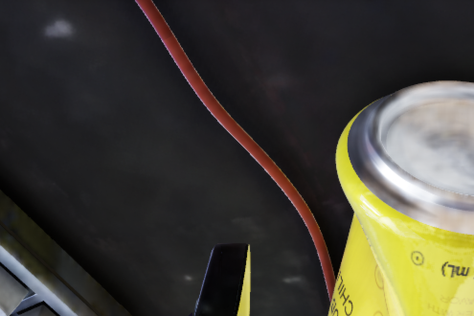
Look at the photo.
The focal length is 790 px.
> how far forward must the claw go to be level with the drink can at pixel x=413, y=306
It's 1.5 cm.
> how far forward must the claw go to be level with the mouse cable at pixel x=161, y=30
It's 6.3 cm.
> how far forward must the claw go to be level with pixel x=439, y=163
It's 4.0 cm.
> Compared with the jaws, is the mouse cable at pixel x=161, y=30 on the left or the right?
Confirmed: left.
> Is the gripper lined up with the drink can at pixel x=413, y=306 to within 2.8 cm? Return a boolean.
True
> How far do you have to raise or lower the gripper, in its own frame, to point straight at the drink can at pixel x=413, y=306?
It's 1.7 cm down in the gripper's frame.
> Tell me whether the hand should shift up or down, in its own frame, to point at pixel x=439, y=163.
The gripper should go up.
